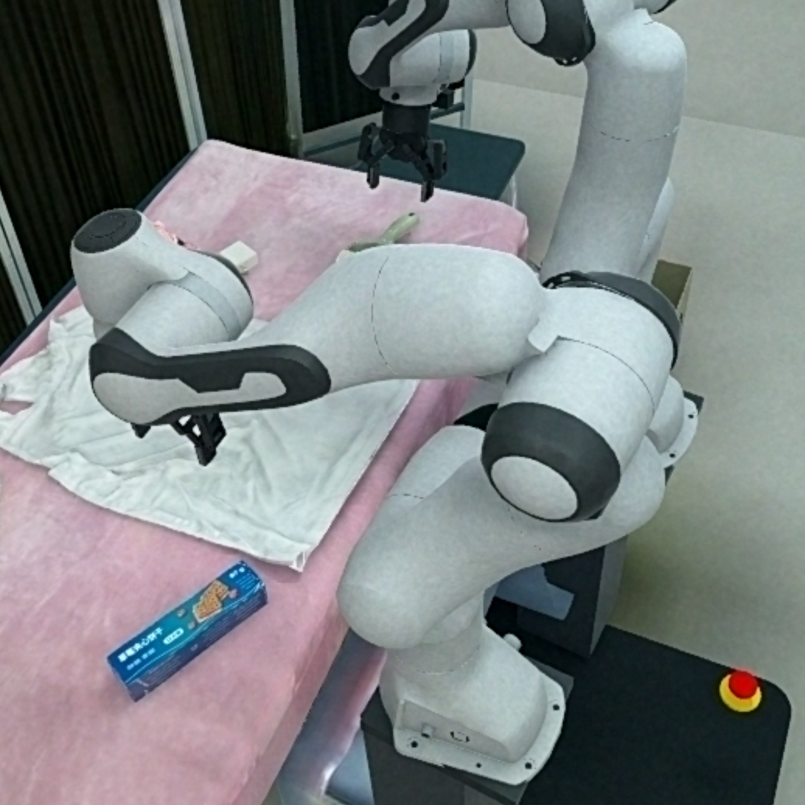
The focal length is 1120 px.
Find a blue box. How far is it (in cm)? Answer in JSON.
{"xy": [149, 662], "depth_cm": 140.2}
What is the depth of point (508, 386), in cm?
85.5
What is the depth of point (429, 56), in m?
1.57
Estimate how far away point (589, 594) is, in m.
1.87
